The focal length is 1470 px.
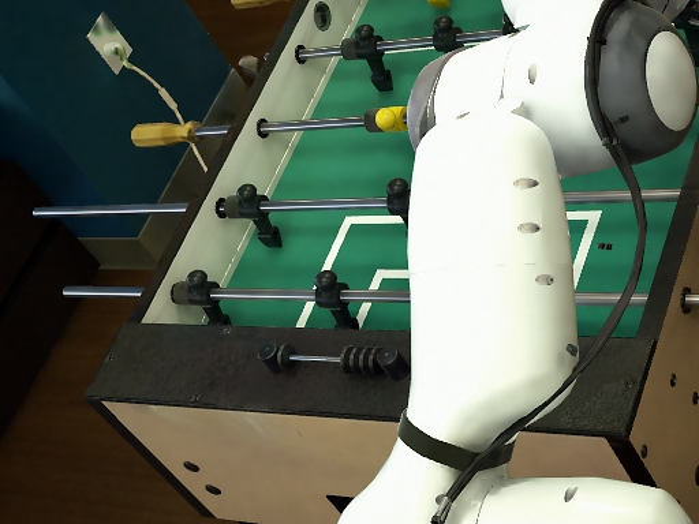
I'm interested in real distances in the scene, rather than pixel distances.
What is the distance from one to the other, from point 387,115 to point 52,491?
1.471 metres

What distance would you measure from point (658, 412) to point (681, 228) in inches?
8.29

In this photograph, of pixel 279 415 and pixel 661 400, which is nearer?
pixel 661 400

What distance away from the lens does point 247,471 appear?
1.850m

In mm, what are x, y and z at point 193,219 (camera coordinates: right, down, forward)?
(-212, -58, 1990)

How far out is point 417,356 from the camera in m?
0.968

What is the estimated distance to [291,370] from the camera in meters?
1.703

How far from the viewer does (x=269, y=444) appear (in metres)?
1.757

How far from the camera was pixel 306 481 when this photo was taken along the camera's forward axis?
180.7 centimetres

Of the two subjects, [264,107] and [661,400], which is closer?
[661,400]

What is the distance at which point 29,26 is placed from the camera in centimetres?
305.8

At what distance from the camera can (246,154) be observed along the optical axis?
2.079m

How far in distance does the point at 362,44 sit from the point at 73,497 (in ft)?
4.457

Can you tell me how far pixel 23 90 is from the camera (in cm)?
304.8

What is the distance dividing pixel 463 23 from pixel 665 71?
122.8 centimetres

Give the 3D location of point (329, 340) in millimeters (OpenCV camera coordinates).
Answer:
(-23, 91, 1706)

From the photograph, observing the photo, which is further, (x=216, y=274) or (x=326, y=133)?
(x=326, y=133)
